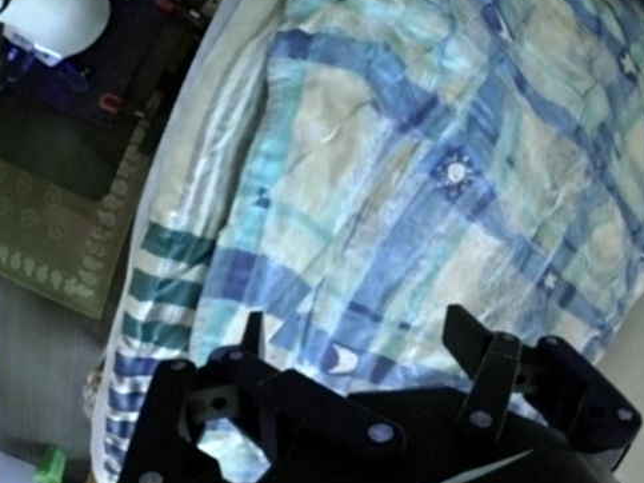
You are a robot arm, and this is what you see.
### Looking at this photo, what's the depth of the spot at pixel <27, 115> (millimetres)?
483mm.

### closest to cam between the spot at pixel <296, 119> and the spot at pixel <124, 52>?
The spot at pixel <296, 119>.

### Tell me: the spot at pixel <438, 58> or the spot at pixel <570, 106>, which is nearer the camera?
The spot at pixel <438, 58>.

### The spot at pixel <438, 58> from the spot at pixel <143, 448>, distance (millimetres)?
512mm.

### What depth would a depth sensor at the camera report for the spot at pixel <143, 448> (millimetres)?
63mm.

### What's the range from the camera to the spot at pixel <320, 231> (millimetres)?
460mm.

